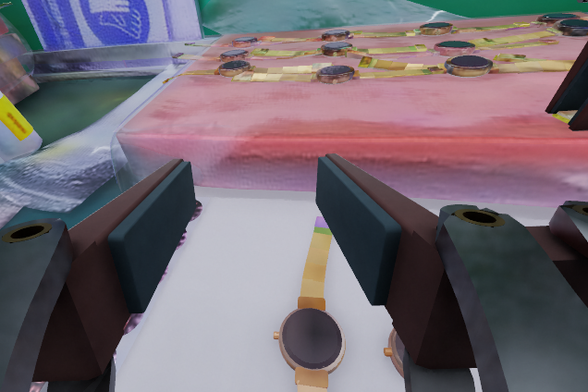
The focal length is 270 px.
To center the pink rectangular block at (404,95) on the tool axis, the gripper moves 13.6 cm to the right and 2.9 cm up.
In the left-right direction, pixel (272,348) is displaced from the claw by 1.0 cm to the right.
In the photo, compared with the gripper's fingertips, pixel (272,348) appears lower.
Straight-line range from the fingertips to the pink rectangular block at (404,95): 21.2 cm.
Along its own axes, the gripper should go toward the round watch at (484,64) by 21.5 cm to the right and 5.6 cm up.
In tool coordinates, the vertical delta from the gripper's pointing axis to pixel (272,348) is 11.0 cm down.
